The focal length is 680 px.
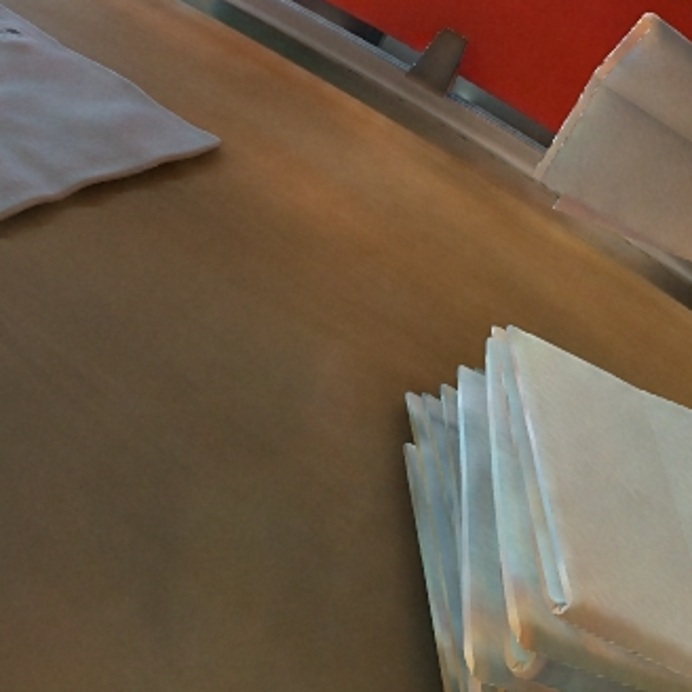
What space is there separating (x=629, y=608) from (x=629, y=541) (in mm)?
33

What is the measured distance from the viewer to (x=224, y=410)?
23.4 centimetres

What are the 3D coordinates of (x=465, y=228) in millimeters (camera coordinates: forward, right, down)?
(532, 96, -92)

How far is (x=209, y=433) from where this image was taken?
0.222m

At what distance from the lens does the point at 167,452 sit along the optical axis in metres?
0.206

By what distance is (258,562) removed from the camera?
19.0 centimetres

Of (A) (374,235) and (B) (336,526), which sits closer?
(B) (336,526)

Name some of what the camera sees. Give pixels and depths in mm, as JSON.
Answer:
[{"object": "folded white towel", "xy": [617, 152], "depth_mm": 373}]

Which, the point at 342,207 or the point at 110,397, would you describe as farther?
the point at 342,207

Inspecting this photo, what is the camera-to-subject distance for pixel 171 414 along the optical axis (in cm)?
21.9

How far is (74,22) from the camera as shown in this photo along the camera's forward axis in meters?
0.485

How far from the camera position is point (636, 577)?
182 millimetres

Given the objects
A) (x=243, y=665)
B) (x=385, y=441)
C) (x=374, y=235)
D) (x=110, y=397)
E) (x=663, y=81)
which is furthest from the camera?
(x=374, y=235)

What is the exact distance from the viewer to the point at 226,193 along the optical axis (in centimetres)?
37.1

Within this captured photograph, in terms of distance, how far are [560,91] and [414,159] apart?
223 millimetres

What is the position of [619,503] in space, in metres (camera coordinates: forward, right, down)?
(0.211, 0.090, 0.055)

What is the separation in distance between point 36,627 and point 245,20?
30.19 inches

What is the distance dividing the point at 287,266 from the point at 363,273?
0.054 m
